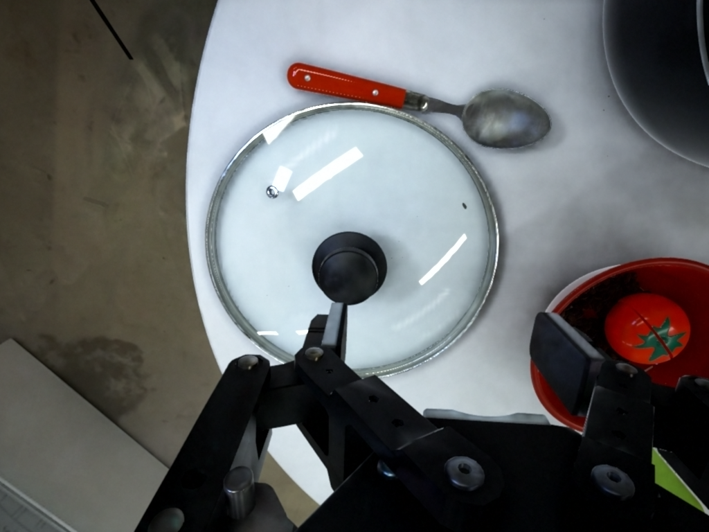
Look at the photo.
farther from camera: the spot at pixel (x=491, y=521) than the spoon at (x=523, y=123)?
No
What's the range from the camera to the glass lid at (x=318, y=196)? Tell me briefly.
I'd estimate 29.6 cm.
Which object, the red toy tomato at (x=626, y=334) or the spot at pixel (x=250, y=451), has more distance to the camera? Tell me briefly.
That would be the red toy tomato at (x=626, y=334).
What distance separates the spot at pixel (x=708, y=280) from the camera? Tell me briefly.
Maybe 28.8 cm.
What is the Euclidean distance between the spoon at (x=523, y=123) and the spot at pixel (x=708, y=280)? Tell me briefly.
Somewhere around 18.0 cm.
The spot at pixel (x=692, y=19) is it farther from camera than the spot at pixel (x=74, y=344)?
No
